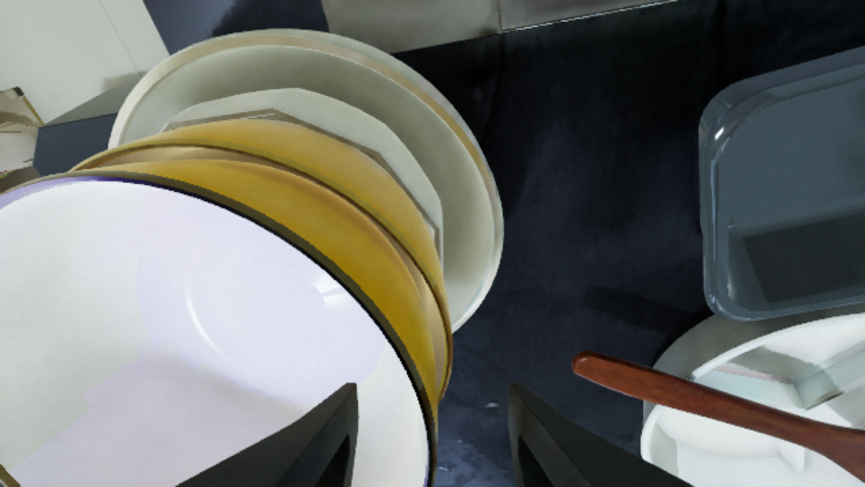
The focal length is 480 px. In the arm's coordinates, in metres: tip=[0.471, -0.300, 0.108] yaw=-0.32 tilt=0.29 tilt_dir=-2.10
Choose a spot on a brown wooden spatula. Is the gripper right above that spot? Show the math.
Brown wooden spatula: at (810, 432)
Going straight down, the gripper lands at: (435, 377)
Error right in the picture ~ 0.207 m
Error up in the picture ~ -0.127 m
Picture right, in the arm's axes = (cos(yaw), sin(yaw)) = (cos(-0.32), sin(-0.32)) = (0.949, -0.315)
Picture up, in the arm's axes = (-sin(yaw), cos(yaw)) = (0.315, 0.949)
Move = error right * picture right + error up * picture up = 0.207 * (0.949, -0.315) + (-0.127) * (0.315, 0.949) = (0.156, -0.186) m
Target = tip + move = (0.471, -0.300) + (0.156, -0.186) = (0.627, -0.486) m
Length of the move = sqrt(0.156**2 + (-0.186)**2) = 0.243 m
Lined up (within 0.02 m)? 0.243 >= 0.02, so no
